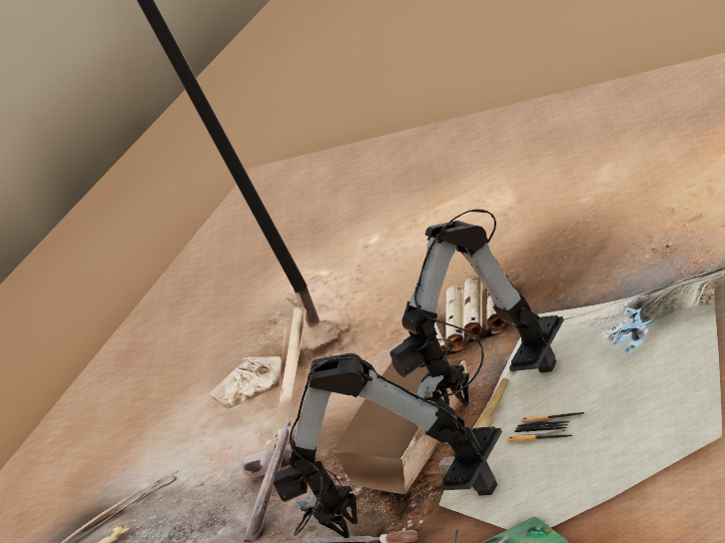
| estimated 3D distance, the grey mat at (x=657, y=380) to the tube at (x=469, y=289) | 0.89 meters |
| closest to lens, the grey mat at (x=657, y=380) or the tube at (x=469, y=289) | The grey mat |
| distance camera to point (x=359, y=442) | 4.01 meters |
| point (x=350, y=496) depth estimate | 3.82 meters |
